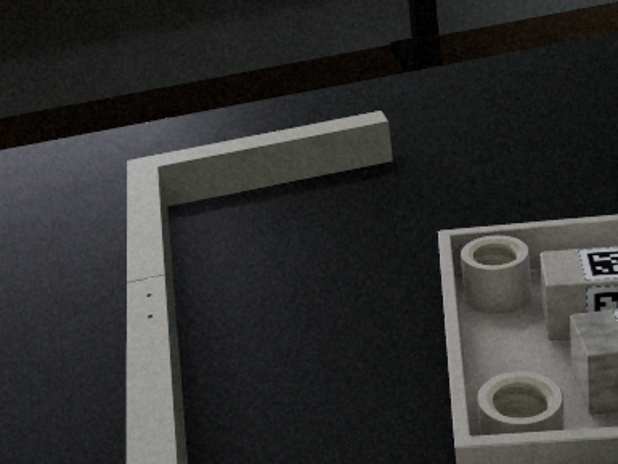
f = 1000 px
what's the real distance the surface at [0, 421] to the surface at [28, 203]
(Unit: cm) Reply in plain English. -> 24.3 cm or so.
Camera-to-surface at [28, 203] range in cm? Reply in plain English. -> It's roughly 68.5 cm from the lens.
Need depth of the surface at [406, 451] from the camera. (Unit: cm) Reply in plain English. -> I'd say 41.2 cm.
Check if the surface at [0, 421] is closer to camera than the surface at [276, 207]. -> yes
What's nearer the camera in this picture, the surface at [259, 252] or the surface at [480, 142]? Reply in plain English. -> The surface at [259, 252] is nearer.
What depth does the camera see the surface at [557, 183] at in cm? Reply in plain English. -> About 59.8 cm.
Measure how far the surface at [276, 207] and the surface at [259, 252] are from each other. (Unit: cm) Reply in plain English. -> Just about 5.5 cm.
